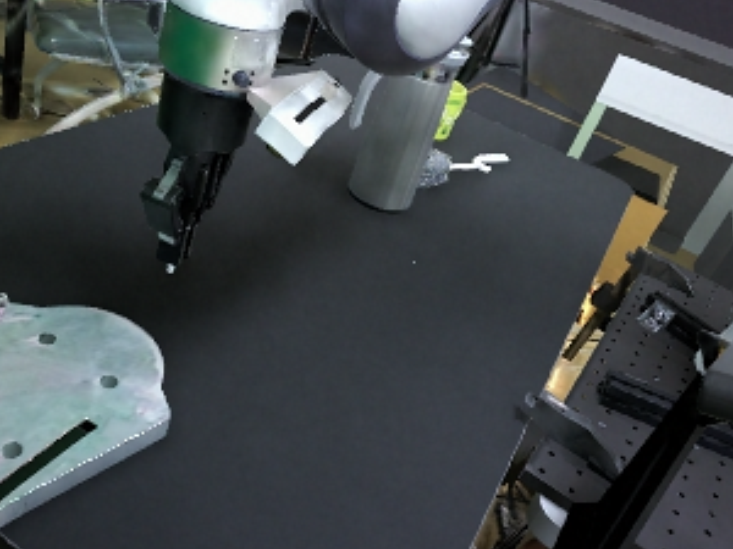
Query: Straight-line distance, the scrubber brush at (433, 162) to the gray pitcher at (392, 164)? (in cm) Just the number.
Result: 15
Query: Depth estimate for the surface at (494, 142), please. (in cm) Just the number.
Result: 144
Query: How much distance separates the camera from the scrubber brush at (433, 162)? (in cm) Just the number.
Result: 113
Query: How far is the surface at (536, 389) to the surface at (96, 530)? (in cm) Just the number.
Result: 49
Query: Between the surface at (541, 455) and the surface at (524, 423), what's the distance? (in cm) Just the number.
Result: 4
